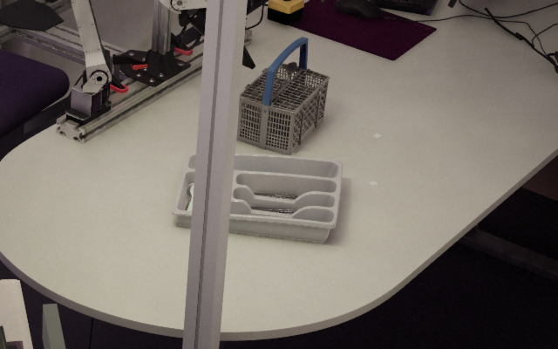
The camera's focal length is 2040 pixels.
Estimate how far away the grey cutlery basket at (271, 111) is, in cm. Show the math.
True size: about 18.4 cm
Edges: (258, 76), (313, 129)
Apparent size = sqrt((313 - 258)^2 + (129 - 76)^2) = 76 px
Depth = focal length * true size / apparent size = 2040 * 18.4 / 76 = 493.9 cm
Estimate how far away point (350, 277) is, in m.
4.374
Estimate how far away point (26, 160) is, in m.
4.681
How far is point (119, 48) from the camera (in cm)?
513.4
